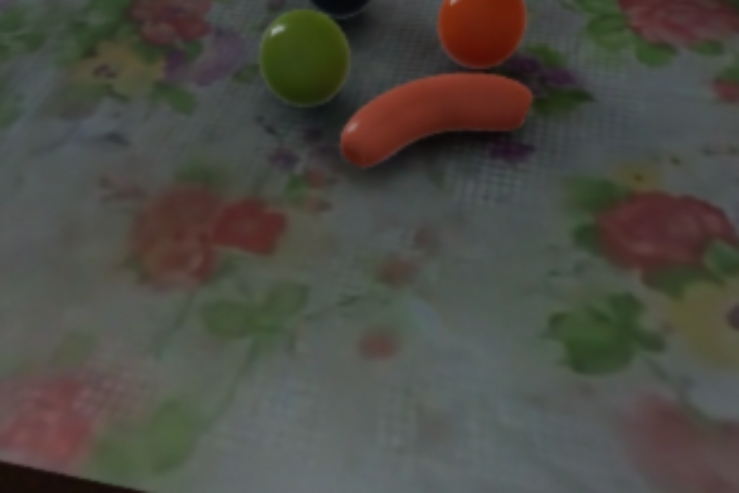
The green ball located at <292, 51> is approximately 0.031 m in width.
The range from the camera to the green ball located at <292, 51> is 0.236 m.
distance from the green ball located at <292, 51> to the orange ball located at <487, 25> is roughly 0.070 m
